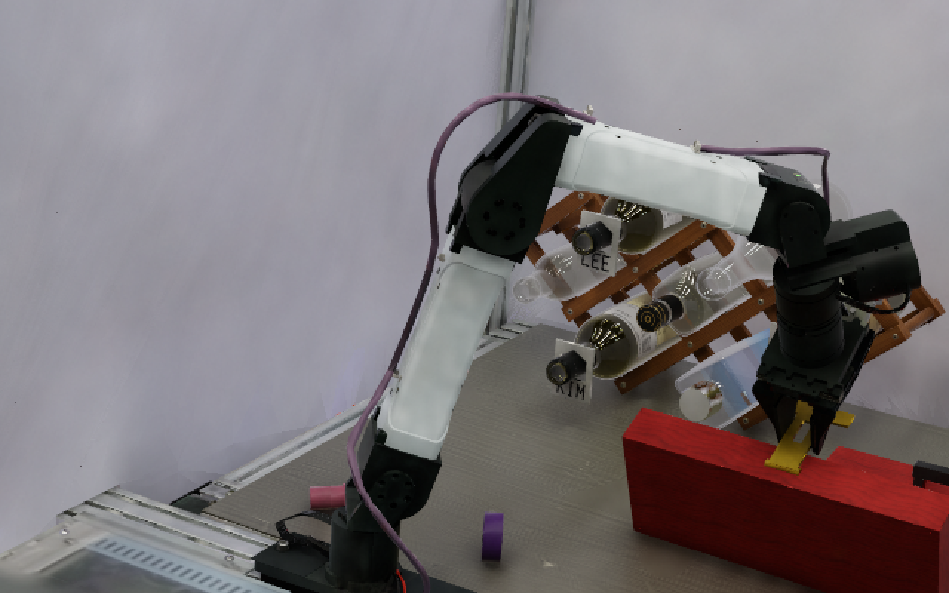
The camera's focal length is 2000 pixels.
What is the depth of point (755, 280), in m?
2.21
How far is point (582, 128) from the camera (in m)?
1.66
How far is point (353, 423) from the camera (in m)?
2.23
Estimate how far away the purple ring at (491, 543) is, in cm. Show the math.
Actual size ≈ 4.7 cm
Endpoints: (490, 563), (494, 513)
Size in the image = √((494 − 490)² + (563 − 513)²) = 50 px
Distance from the camera = focal length × actual size ÷ size in the image = 2000 × 4.7 ÷ 50 = 188.0 cm
